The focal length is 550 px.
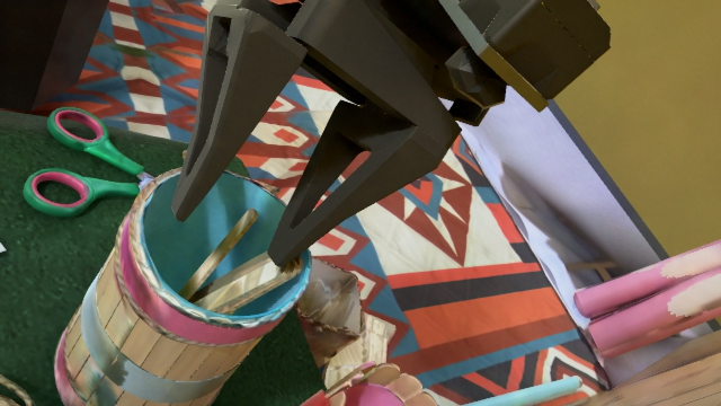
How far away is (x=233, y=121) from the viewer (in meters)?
0.177

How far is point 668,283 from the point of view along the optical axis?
1107 millimetres

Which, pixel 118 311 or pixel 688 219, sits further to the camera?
pixel 688 219

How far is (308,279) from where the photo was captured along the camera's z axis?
0.230 m

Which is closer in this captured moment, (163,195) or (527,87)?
(527,87)

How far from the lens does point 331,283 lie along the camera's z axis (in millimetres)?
704

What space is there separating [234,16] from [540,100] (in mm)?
99

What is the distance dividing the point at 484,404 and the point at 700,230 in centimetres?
135.3

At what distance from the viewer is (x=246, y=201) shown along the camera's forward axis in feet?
0.836

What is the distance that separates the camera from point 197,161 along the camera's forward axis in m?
0.192

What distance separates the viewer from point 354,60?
0.178 meters

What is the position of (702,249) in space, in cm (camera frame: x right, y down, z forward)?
(66.7, 9.1, 107.4)

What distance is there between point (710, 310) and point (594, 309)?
226mm

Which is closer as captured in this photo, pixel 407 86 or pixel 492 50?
pixel 492 50

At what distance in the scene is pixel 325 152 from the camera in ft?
0.777

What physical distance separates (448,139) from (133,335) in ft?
0.458

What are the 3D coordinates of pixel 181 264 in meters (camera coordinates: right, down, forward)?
(-0.095, 0.033, 0.292)

